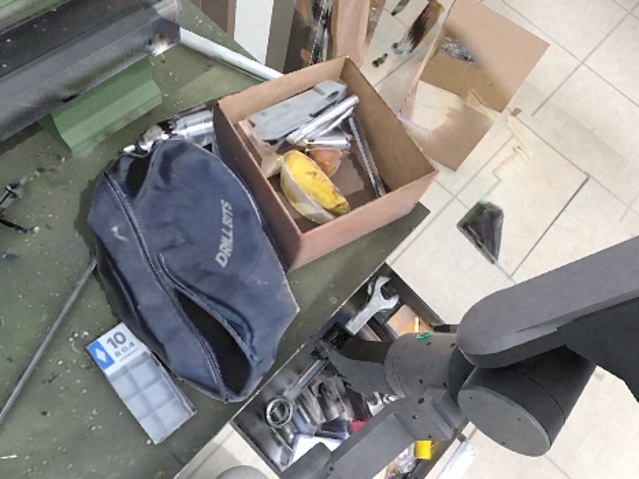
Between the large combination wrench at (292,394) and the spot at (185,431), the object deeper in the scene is the large combination wrench at (292,394).
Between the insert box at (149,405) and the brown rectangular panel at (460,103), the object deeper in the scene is the brown rectangular panel.
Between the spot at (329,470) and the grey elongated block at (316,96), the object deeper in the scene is the grey elongated block at (316,96).
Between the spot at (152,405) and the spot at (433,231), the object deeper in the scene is the spot at (433,231).
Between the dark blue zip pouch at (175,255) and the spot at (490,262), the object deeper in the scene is the spot at (490,262).
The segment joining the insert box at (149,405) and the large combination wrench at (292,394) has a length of 0.169 m.
